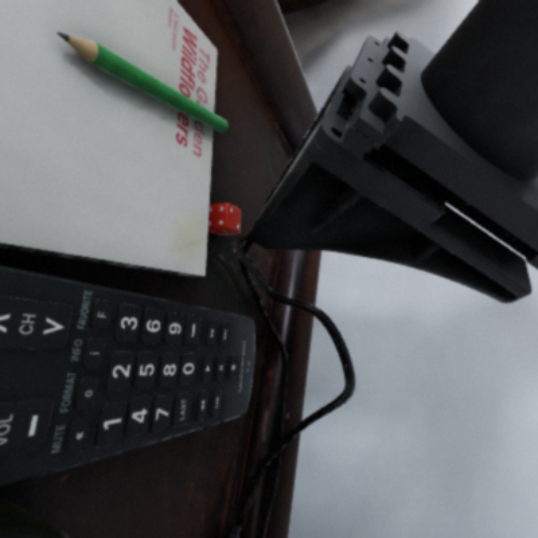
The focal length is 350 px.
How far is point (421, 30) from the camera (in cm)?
42.3
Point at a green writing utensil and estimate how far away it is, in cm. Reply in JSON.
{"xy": [109, 66], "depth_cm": 11.8}
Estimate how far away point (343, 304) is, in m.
0.313
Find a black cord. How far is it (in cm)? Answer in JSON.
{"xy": [336, 402], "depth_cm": 16.9}
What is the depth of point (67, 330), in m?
0.091
